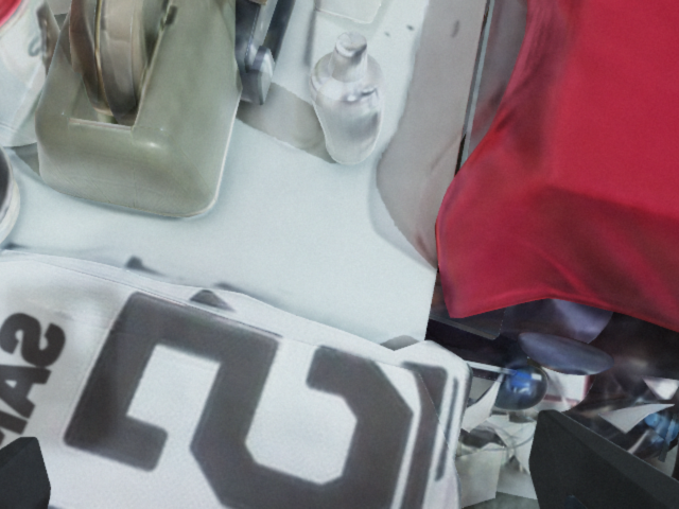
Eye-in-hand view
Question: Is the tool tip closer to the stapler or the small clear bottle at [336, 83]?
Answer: The small clear bottle.

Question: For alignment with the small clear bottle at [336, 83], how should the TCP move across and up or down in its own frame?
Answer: Right by 0.021 metres, then up by 0.028 metres.

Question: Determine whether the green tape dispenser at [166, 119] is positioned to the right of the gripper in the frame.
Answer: No.

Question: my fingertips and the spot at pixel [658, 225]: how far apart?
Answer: 0.228 metres.

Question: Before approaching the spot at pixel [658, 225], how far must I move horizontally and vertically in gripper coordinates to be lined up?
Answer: Right by 0.163 metres, then down by 0.027 metres.

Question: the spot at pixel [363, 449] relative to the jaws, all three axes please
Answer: Right by 0.031 metres, then down by 0.134 metres, then forward by 0.134 metres.

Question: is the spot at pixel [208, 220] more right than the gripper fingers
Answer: No.

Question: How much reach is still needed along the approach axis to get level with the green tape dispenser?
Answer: 0.192 metres.

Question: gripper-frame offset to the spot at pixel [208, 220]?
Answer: Left by 0.051 metres, then down by 0.056 metres, then forward by 0.238 metres.

